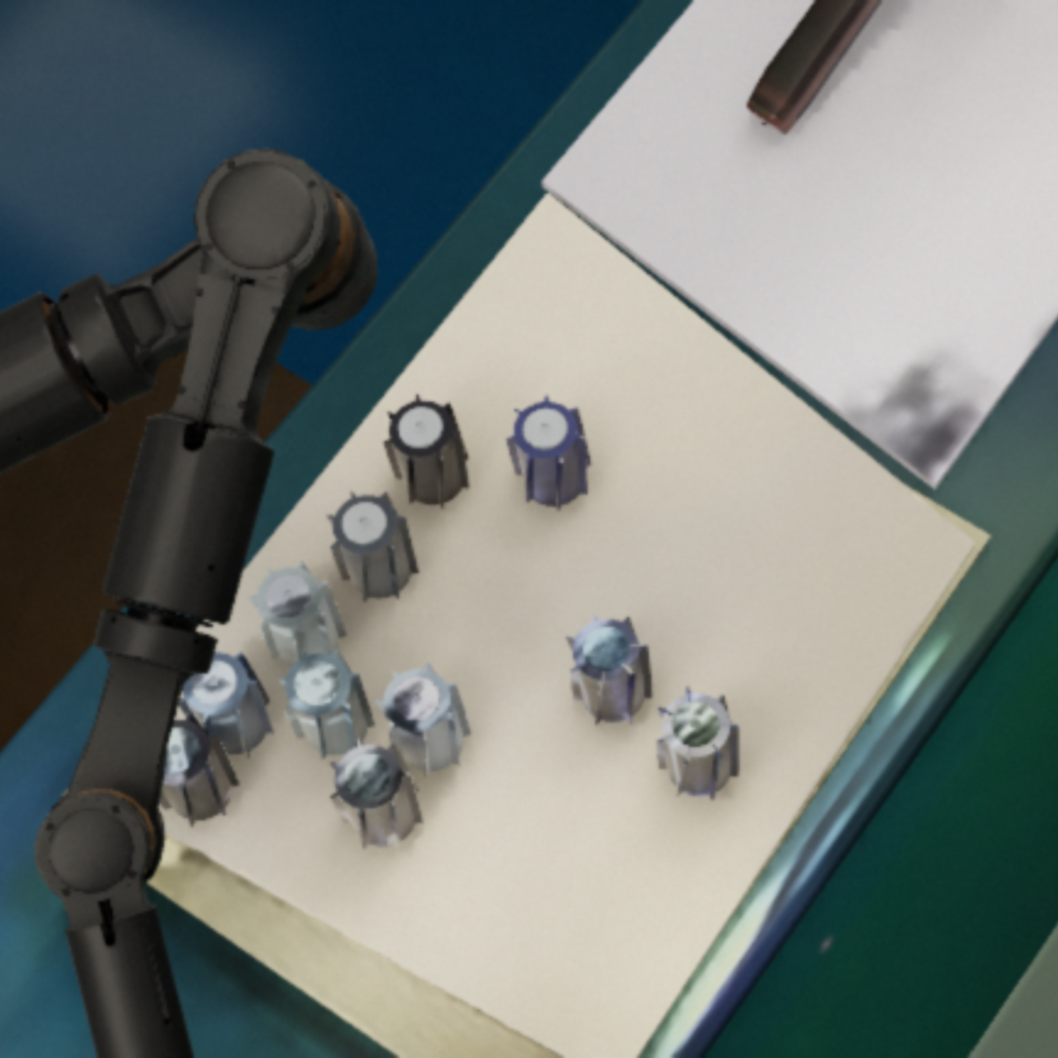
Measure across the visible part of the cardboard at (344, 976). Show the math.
Actual size: about 4.2 cm
Endpoints: (326, 1008), (362, 945)
Apparent size = sqrt((362 - 326)^2 + (1008 - 945)^2) = 73 px
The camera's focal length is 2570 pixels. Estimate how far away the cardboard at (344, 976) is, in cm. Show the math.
Distance = focal length * actual size / apparent size = 2570 * 4.2 / 73 = 147.9 cm
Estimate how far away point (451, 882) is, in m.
1.53
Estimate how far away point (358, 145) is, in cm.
268.3
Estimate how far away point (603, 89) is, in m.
1.78
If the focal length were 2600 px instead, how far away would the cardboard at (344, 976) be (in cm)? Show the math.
Distance = focal length * actual size / apparent size = 2600 * 4.2 / 73 = 149.6 cm
